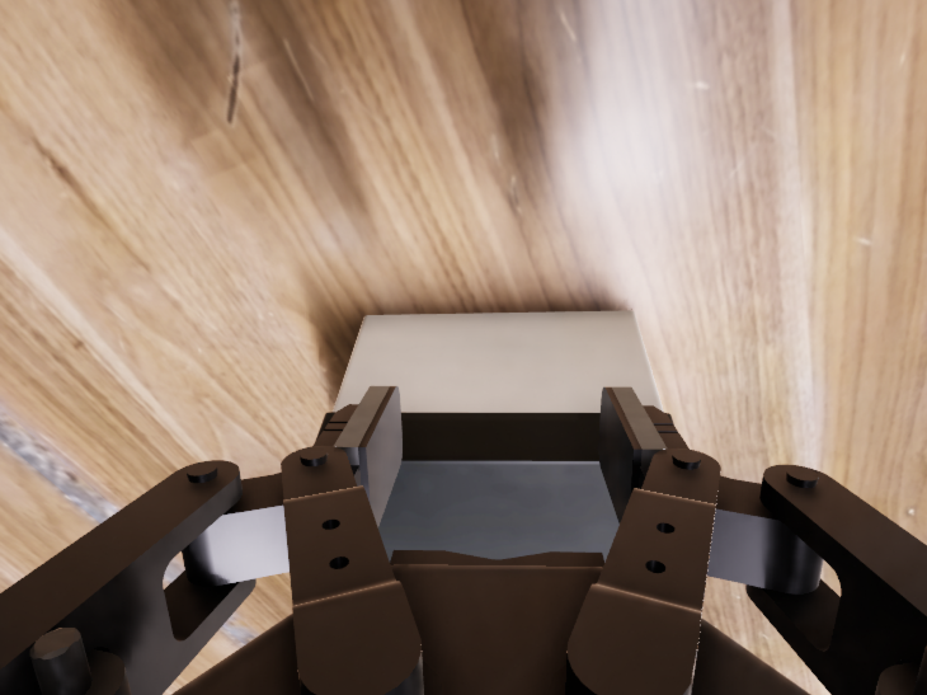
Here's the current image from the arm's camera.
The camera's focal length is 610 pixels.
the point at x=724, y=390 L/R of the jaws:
Right.
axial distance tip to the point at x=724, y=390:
11.2 centimetres.
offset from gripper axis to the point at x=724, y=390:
9.8 centimetres to the right and 3.4 centimetres down.
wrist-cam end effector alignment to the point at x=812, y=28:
9.3 centimetres to the right and 10.1 centimetres up.
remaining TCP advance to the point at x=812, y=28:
6.7 centimetres.
